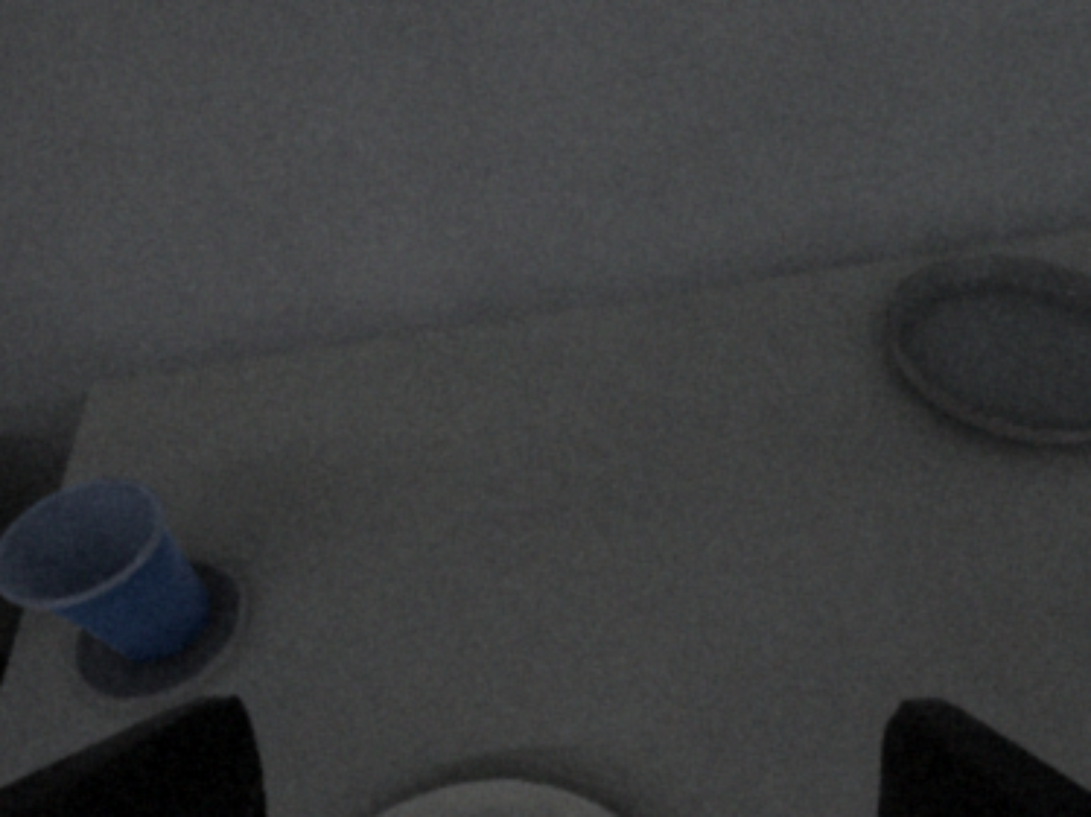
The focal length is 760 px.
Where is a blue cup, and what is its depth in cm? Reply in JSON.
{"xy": [53, 547], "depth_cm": 36.2}
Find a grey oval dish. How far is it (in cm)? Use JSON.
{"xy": [1028, 377], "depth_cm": 51.2}
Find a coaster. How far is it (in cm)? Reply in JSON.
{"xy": [205, 655], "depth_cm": 38.9}
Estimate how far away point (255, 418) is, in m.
0.501
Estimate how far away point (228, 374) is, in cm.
52.8
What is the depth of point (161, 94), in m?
0.406
